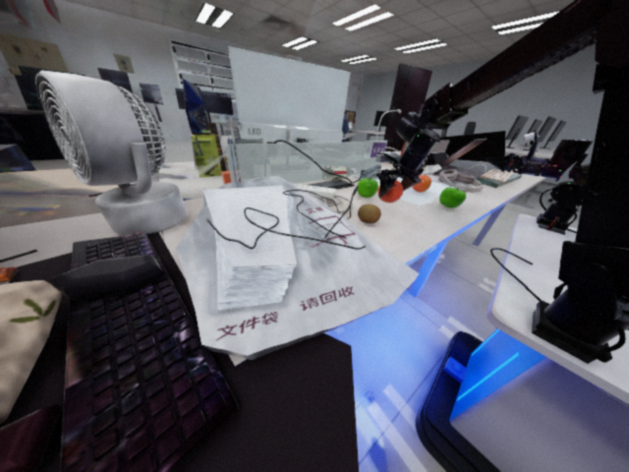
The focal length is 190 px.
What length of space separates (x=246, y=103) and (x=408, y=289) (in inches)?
57.60

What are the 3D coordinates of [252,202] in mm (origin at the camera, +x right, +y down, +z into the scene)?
(-152, -83, 454)

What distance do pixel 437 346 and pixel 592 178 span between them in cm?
107.7

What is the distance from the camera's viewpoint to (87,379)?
0.652 ft

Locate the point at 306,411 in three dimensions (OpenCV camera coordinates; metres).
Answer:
(-0.009, 0.189, 0.200)

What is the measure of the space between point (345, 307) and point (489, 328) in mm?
1373

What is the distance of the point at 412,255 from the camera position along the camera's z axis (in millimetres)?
448

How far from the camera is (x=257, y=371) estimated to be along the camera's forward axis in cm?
22.9

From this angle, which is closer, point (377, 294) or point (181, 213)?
point (377, 294)

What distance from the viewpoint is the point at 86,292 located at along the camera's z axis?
0.850 ft

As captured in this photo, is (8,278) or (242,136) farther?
(242,136)

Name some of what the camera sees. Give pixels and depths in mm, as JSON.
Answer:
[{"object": "grey headphones", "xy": [448, 178], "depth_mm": 989}, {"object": "desk fan", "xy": [122, 156], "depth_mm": 348}]

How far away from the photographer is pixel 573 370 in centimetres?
26.8

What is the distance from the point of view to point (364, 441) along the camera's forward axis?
2.294 feet

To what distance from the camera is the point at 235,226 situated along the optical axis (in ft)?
1.191

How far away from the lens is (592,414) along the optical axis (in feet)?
1.213

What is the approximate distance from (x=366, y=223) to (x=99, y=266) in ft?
1.856

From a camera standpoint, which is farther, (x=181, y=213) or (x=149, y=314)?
(x=181, y=213)
